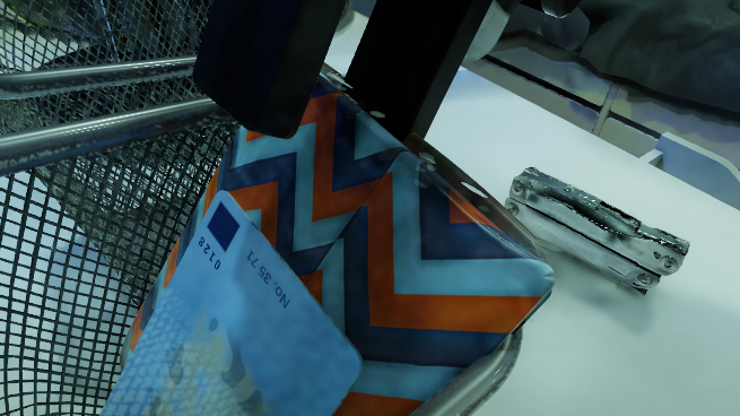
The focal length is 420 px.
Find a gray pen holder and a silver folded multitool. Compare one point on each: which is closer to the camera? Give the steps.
Gray pen holder: pixel (95, 139), depth ≈ 9.1 cm
Silver folded multitool: pixel (529, 197), depth ≈ 23.7 cm
Comparison: 9.1 < 23.7
Closer: gray pen holder
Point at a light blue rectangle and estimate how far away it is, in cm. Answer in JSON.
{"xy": [228, 365], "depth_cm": 8.5}
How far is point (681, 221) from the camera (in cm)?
28.4
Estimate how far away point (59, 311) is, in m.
0.103
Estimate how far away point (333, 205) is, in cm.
7.7
